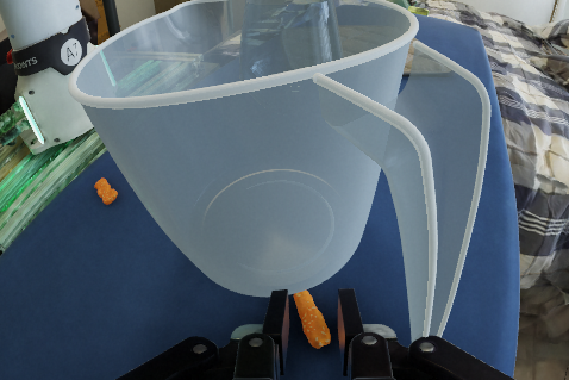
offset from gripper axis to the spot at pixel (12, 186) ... left by 40 cm, up by 3 cm
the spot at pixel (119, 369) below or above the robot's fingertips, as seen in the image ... below
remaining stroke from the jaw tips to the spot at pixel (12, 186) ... 14 cm
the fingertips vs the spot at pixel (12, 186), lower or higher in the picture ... lower
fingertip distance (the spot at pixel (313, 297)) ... 1 cm
